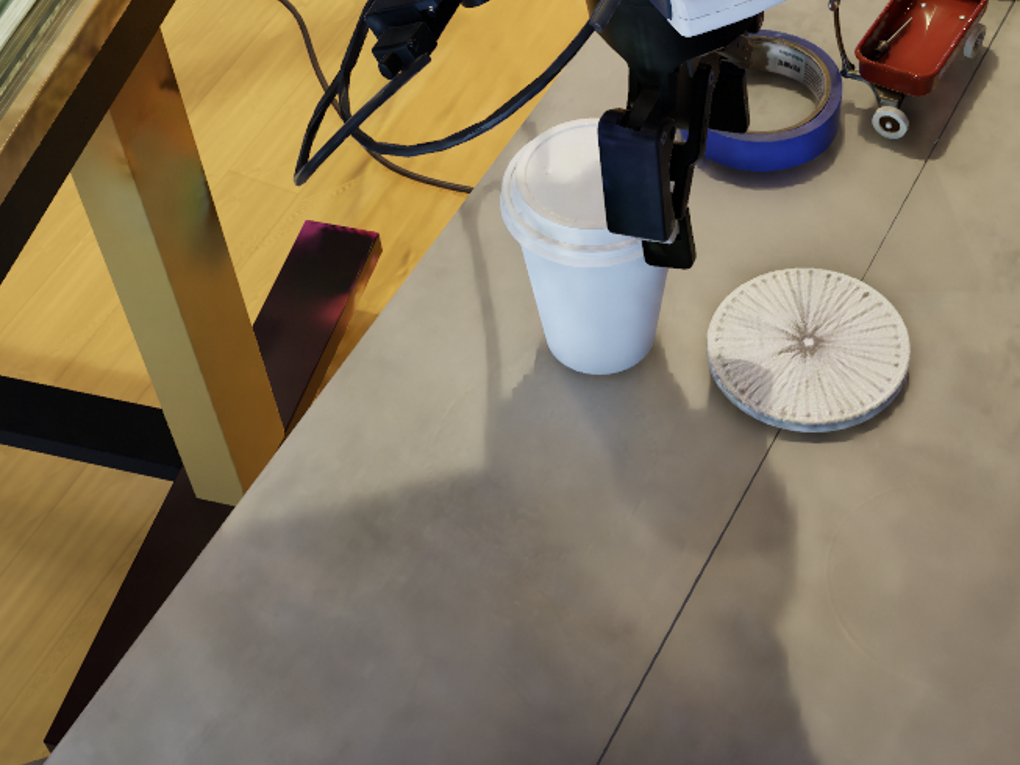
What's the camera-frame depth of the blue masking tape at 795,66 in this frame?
~108.2 centimeters
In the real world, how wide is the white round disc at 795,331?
~10.4 centimeters
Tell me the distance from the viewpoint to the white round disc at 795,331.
~95.4 centimeters
